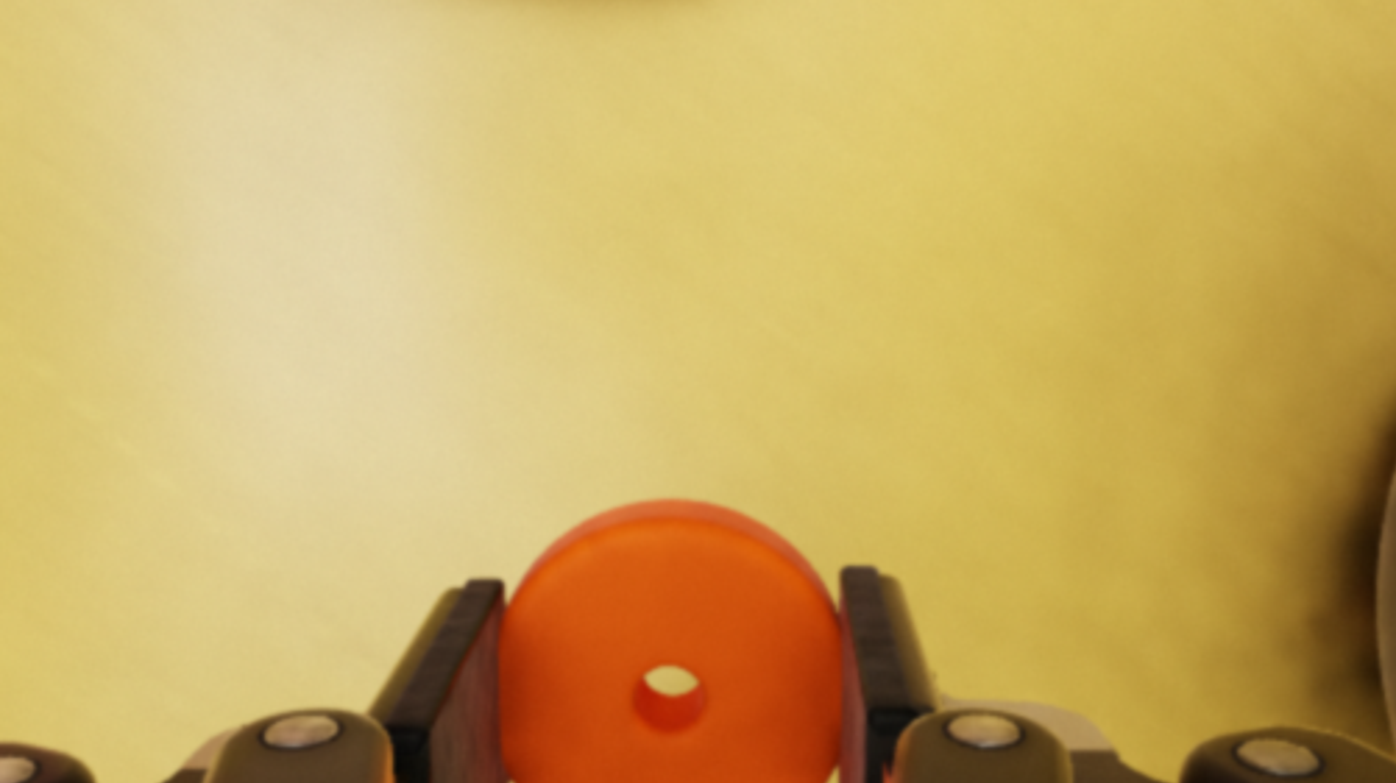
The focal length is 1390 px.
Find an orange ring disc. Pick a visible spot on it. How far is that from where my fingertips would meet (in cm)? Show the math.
Where the fingertips would meet: pixel (671, 679), depth ≈ 14.2 cm
Orange ring disc: pixel (753, 703), depth ≈ 13.6 cm
Forward = object depth - fingertip depth = 13.6 - 14.2 = -0.6 cm
Right of the fingertips ≈ 0.8 cm
Down from the fingertips ≈ 0.1 cm
Total distance = sqrt(forward^2 + right^2 + down^2) = sqrt((-0.6)^2 + 0.8^2 + 0.1^2) = 1.0 cm
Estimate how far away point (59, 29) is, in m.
0.216
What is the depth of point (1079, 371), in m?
0.227
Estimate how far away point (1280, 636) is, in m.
0.236
